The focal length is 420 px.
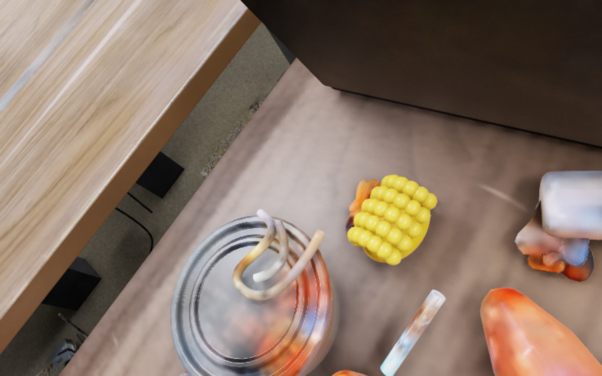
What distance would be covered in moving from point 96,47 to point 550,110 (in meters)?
0.481

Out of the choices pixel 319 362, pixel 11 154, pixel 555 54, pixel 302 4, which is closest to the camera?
pixel 555 54

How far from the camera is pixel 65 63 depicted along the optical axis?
513 millimetres

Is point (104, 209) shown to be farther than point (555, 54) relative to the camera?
Yes

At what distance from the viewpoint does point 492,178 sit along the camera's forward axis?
33.6cm

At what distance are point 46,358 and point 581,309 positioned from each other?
1702 millimetres

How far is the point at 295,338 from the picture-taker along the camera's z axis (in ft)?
0.937

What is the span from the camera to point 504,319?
245mm

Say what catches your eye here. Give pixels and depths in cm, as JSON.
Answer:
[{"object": "round tub", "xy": [273, 276], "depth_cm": 31.1}, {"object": "toy corn", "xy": [387, 240], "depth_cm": 30.1}]

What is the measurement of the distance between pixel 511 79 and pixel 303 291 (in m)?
0.193

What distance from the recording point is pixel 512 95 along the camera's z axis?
27.8 centimetres

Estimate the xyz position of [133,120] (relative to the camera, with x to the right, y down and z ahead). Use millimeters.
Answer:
(-164, -67, 409)

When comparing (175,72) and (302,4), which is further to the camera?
(175,72)

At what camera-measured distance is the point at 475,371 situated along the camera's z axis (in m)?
0.285

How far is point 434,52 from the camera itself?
0.263 m

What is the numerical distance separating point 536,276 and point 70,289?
153.9 centimetres

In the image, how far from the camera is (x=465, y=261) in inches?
12.49

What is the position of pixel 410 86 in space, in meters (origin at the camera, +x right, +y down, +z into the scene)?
(0.088, -0.081, 0.335)
